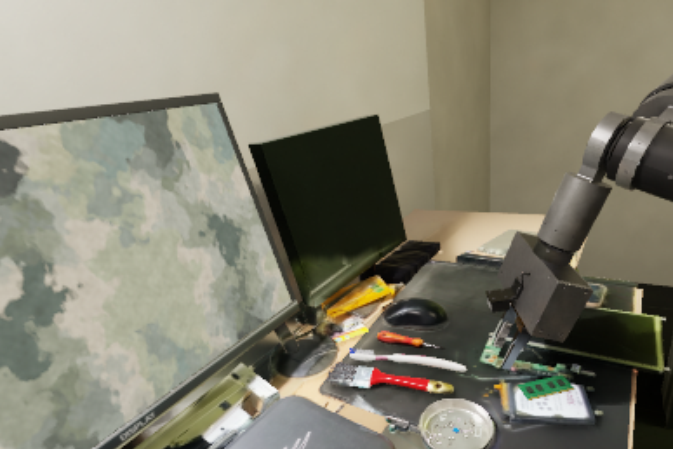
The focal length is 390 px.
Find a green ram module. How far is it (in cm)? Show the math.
Pixel: (557, 385)
Edges: (521, 393), (568, 382)
Size in the image = √((568 - 521)² + (393 - 382)²) = 48 px
Real size ≈ 6.7 cm
Distance = focal length · real size / size in the image = 390 · 6.7 / 48 = 54.4 cm
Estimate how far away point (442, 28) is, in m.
1.418
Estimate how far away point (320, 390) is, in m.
0.601
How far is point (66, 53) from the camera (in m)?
0.444
